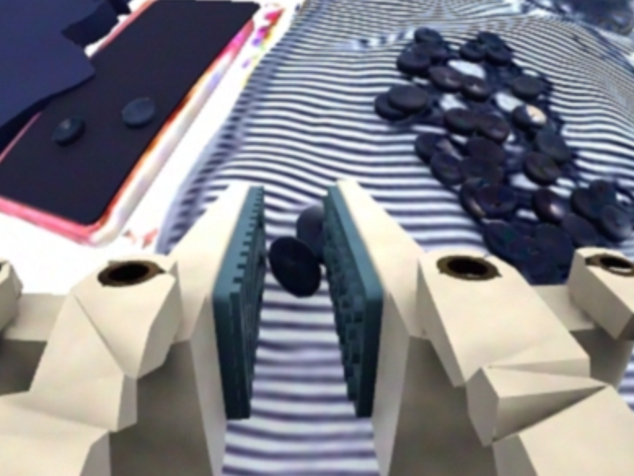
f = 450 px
(1) Quick check: width of the black button near (302, 268)? Measure in cm.
Solution: 1.1 cm
(2) I want to know how far the black button near (302, 268) is from the camera.
1. 20.0 cm
2. 10.3 cm
Solution: 2
(3) What's the depth of the phone in this frame?
1. 14.7 cm
2. 47.1 cm
3. 26.3 cm
Solution: 1
(4) Compute the norm of the vector from the black button near (302, 268) to the phone near (48, 194).
1. 10.5 cm
2. 38.9 cm
3. 20.2 cm
Solution: 1
